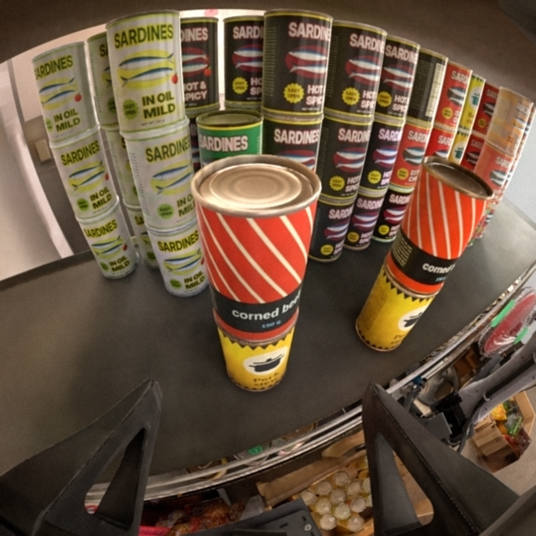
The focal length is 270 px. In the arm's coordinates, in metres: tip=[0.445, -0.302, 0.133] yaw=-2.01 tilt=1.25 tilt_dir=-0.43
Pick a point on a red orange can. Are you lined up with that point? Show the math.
Red orange can: at (271, 229)
Where the gripper would land if it went straight down: (260, 440)
Offset right in the image: about 0.000 m
Offset up in the image: about 0.045 m
Image right, in the arm's axes = (cos(yaw), sin(yaw)) = (cos(-2.01), sin(-2.01)) = (-0.425, -0.905)
Image up, in the arm's axes = (-sin(yaw), cos(yaw)) = (0.905, -0.425)
Move = offset right * image right + offset up * image up = 0.000 * (-0.425, -0.905) + 0.045 * (0.905, -0.425) = (0.041, -0.019) m
Target = tip + move = (0.445, -0.302) + (0.041, -0.019) = (0.486, -0.321) m
Distance to move = sqrt(0.041^2 + (-0.019)^2) = 0.045 m
Lined up (within 0.02 m)? 0.045 >= 0.02, so no
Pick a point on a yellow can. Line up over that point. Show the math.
Yellow can: at (254, 372)
Where the gripper would land if it went straight down: (260, 440)
Offset right in the image: about -0.007 m
Offset up in the image: about 0.043 m
Image right, in the arm's axes = (cos(yaw), sin(yaw)) = (cos(-2.01), sin(-2.01)) = (-0.425, -0.905)
Image up, in the arm's axes = (-sin(yaw), cos(yaw)) = (0.905, -0.425)
Move = offset right * image right + offset up * image up = -0.007 * (-0.425, -0.905) + 0.043 * (0.905, -0.425) = (0.042, -0.012) m
Target = tip + move = (0.445, -0.302) + (0.042, -0.012) = (0.487, -0.314) m
Distance to move = sqrt(0.042^2 + (-0.012)^2) = 0.044 m
Lined up already (within 0.02 m)? 0.044 >= 0.02, so no
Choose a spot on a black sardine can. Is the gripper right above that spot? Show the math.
Black sardine can: at (300, 71)
Where the gripper would land if it went straight down: (260, 440)
Offset right in the image: about 0.016 m
Offset up in the image: about 0.182 m
Image right, in the arm's axes = (cos(yaw), sin(yaw)) = (cos(-2.01), sin(-2.01)) = (-0.425, -0.905)
Image up, in the arm's axes = (-sin(yaw), cos(yaw)) = (0.905, -0.425)
Move = offset right * image right + offset up * image up = 0.016 * (-0.425, -0.905) + 0.182 * (0.905, -0.425) = (0.158, -0.092) m
Target = tip + move = (0.445, -0.302) + (0.158, -0.092) = (0.603, -0.394) m
Distance to move = sqrt(0.158^2 + (-0.092)^2) = 0.183 m
Lined up (within 0.02 m)? 0.183 >= 0.02, so no
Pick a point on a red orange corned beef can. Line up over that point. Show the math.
Red orange corned beef can: at (451, 196)
Where the gripper would land if it went straight down: (260, 440)
Offset right in the image: about 0.102 m
Offset up in the image: about 0.090 m
Image right, in the arm's axes = (cos(yaw), sin(yaw)) = (cos(-2.01), sin(-2.01)) = (-0.425, -0.905)
Image up, in the arm's axes = (-sin(yaw), cos(yaw)) = (0.905, -0.425)
Move = offset right * image right + offset up * image up = 0.102 * (-0.425, -0.905) + 0.090 * (0.905, -0.425) = (0.038, -0.131) m
Target = tip + move = (0.445, -0.302) + (0.038, -0.131) = (0.483, -0.433) m
Distance to move = sqrt(0.038^2 + (-0.131)^2) = 0.136 m
Lined up already (within 0.02 m)? 0.136 >= 0.02, so no
